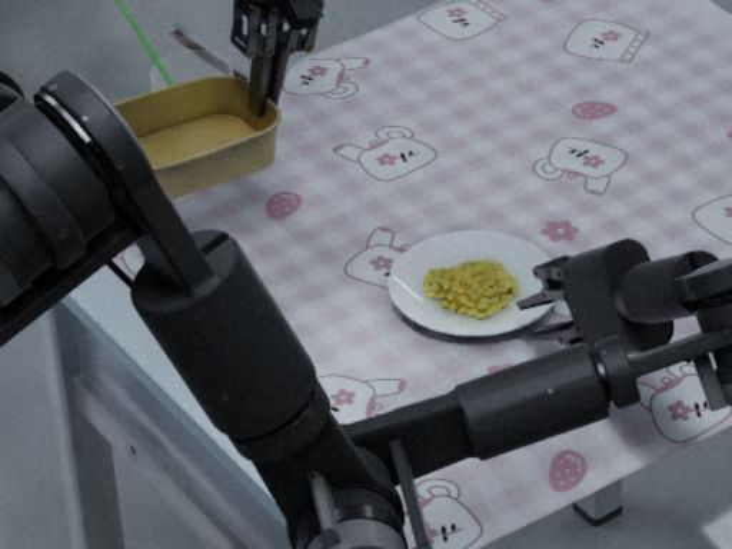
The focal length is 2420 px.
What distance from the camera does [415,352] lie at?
84.26 inches

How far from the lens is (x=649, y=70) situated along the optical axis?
8.189 feet

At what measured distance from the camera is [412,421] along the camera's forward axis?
1.772 m

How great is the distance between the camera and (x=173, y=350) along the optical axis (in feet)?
5.274

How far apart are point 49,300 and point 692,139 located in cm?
101.2

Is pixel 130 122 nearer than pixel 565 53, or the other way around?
pixel 130 122

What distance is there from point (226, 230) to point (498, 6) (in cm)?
48.5

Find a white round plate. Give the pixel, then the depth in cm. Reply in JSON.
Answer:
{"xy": [471, 250], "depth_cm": 224.3}

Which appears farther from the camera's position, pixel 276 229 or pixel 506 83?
pixel 506 83

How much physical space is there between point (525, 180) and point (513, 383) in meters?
0.605

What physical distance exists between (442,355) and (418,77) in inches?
17.94

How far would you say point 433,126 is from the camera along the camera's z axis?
242.6 cm

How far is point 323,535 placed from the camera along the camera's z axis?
1666 mm

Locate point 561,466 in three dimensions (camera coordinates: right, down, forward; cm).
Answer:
(16.4, 16.2, 203.3)

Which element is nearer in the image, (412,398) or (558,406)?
(558,406)

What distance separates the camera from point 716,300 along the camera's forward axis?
1.763 m

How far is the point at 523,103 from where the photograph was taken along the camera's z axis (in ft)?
8.052

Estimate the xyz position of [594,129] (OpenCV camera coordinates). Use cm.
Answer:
(22.8, -14.5, 241.3)
